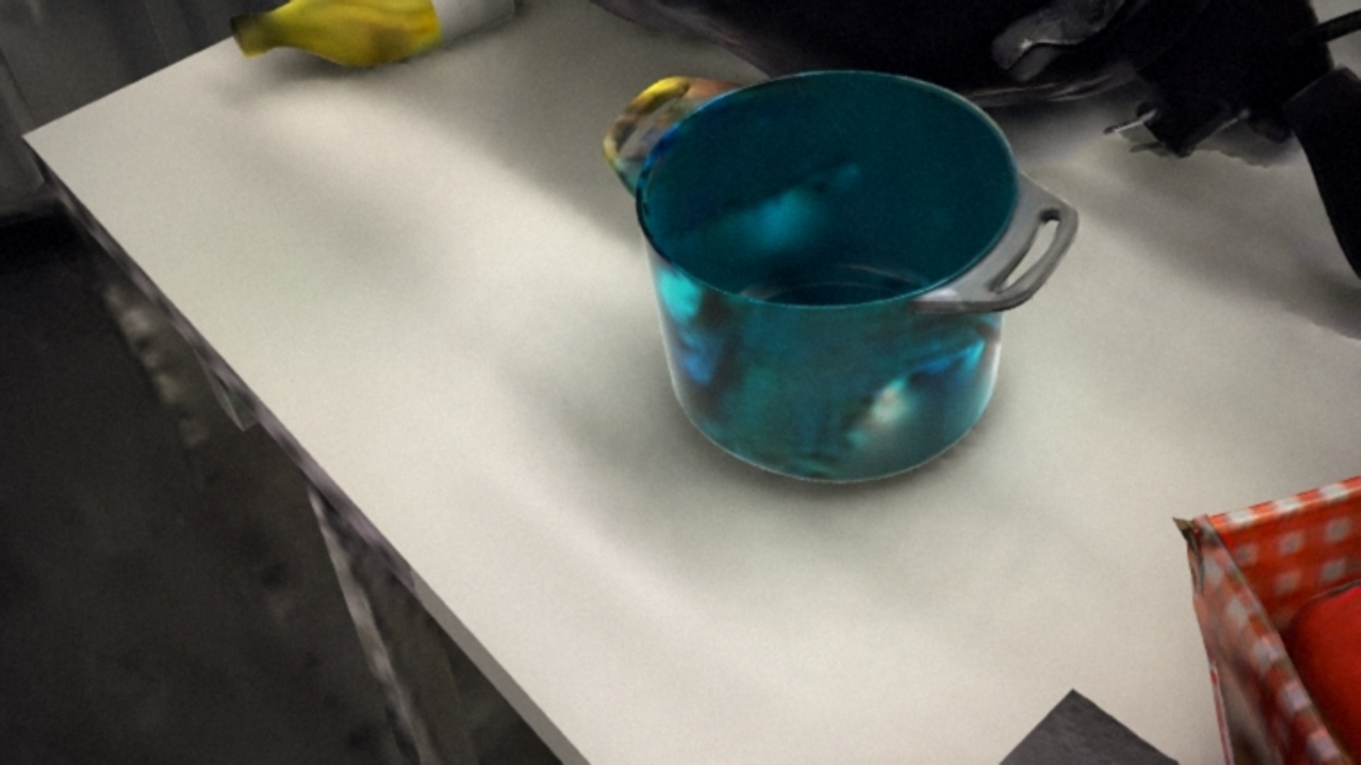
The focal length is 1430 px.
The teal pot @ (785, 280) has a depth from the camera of 50.9 centimeters.
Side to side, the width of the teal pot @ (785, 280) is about 11.9 centimeters.
